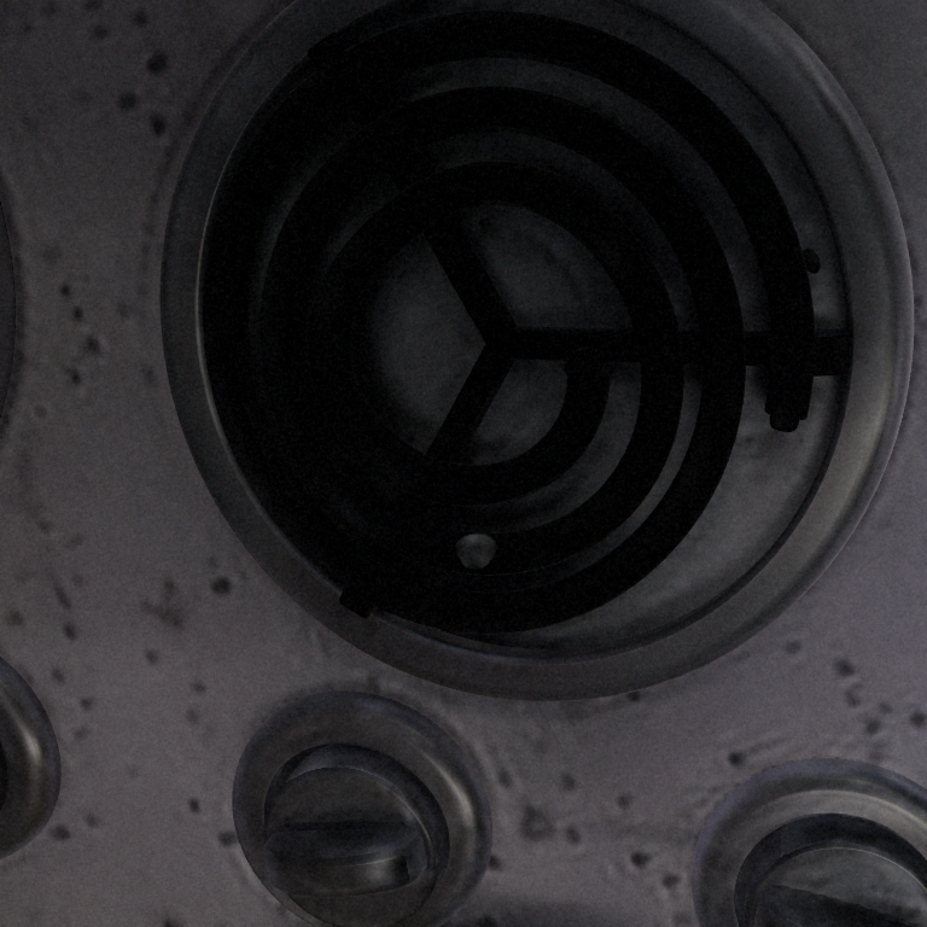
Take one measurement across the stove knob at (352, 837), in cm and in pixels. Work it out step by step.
Real span ≈ 3.6 cm
Endpoints: (278, 788), (433, 891)
Span in the image = √((433 − 278)² + (891 − 788)²) = 186 px
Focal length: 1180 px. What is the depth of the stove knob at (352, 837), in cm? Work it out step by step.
Distance = focal length × real span / span in the image = 1180 × 3.6 / 186 = 22.8 cm
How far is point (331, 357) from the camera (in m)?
0.197
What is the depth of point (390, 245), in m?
0.191
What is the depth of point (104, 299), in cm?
22.3
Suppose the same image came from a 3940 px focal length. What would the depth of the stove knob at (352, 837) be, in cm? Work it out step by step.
Distance = focal length × real span / span in the image = 3940 × 3.6 / 186 = 76.3 cm
